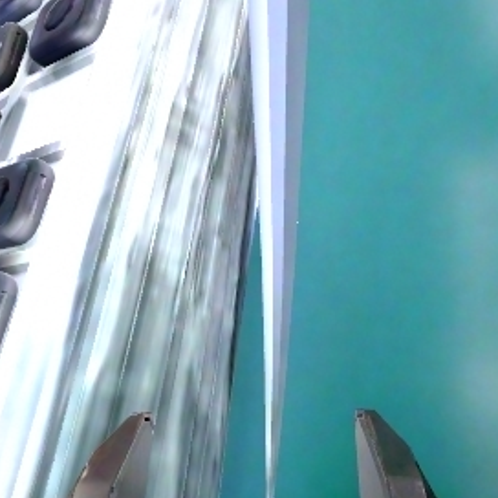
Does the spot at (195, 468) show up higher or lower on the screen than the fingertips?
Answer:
Lower
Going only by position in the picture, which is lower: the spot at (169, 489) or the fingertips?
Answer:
The spot at (169, 489)
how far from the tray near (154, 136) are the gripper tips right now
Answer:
7.0 inches
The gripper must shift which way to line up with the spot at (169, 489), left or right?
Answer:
Left
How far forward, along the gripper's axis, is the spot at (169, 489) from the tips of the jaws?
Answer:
1.7 inches
